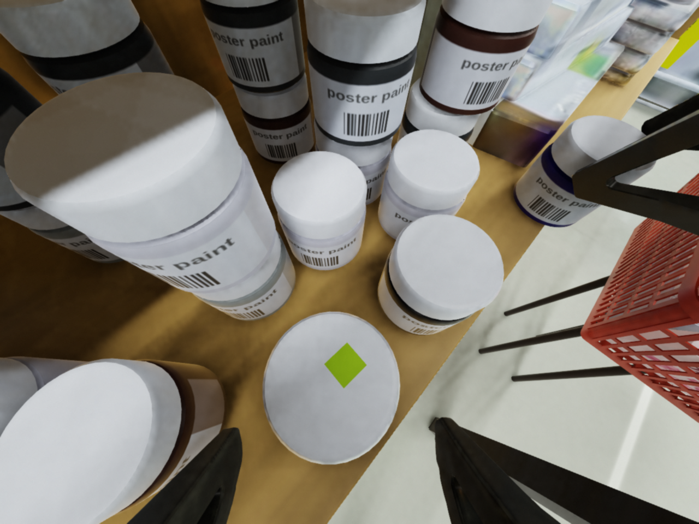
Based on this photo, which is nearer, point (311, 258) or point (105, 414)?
point (105, 414)

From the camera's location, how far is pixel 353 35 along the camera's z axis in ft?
0.284

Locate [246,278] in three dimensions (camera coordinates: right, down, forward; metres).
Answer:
(-0.039, 0.006, 0.093)

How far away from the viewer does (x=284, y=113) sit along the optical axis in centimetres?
15.7

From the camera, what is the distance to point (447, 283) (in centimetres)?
9.7

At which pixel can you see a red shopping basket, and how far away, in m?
(659, 315), 0.276 m

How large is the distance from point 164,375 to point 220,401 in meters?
0.036

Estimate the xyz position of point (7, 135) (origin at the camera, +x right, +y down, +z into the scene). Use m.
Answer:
(-0.125, -0.046, 0.090)

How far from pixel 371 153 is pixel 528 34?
0.275ft

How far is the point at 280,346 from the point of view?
0.086 m

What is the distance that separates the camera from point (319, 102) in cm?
11.6

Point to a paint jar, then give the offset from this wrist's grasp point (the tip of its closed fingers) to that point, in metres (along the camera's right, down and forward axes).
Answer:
[473,87], offset (0.067, -0.150, 0.039)

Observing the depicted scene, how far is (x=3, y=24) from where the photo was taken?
0.273 ft

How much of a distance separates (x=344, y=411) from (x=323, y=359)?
0.67 inches

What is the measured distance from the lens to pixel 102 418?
0.076 meters

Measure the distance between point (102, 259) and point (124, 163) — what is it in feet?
0.459

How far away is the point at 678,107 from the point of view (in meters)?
0.134

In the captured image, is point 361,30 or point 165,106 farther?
point 361,30

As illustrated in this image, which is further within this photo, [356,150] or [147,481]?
[356,150]
